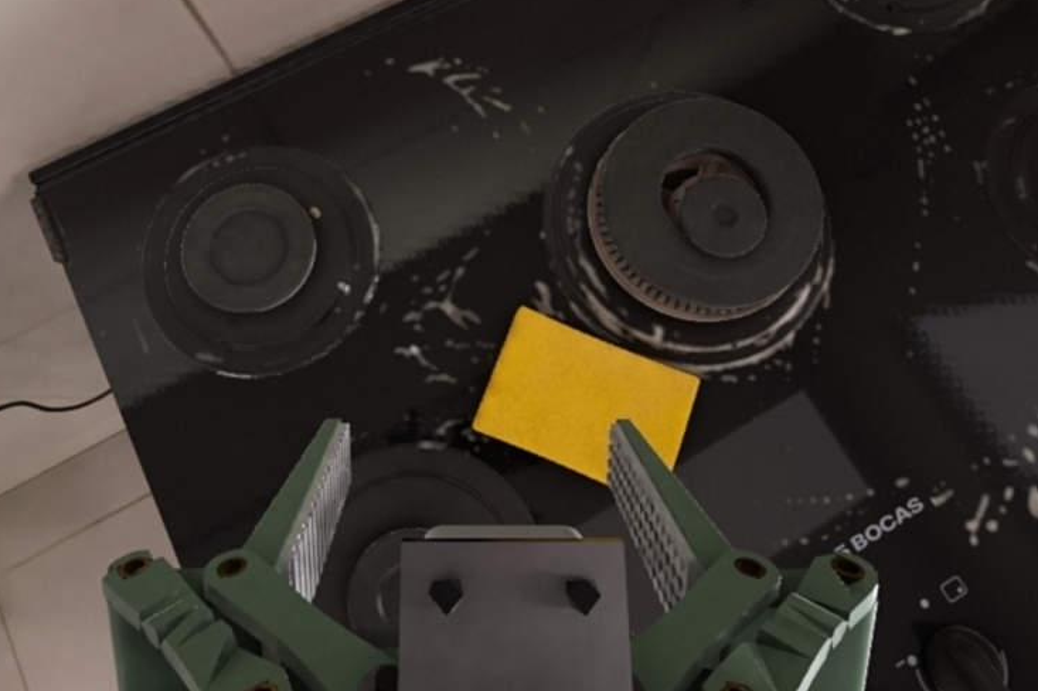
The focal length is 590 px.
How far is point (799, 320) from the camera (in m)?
0.383
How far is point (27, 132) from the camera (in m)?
0.381
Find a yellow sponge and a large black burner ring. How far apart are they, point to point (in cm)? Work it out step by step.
Yellow sponge: pixel (572, 388), depth ~ 35.5 cm
Large black burner ring: pixel (700, 279), depth ~ 35.8 cm
Gap in the image plane ~ 10.2 cm
Depth gap = 35.8 - 35.5 = 0.3 cm
Straight-line distance = sqrt(gap in the image plane**2 + depth gap**2) = sqrt(10.2**2 + 0.3**2) = 10.2 cm
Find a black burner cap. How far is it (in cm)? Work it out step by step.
Position in the image: (259, 227)
Edges: (181, 248), (314, 248)
Span in the image = 314 - 181 = 133 px
Real span ~ 8.3 cm
Distance from the camera = focal length * real span / span in the image = 590 * 8.3 / 133 = 36.8 cm
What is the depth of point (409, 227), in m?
0.399
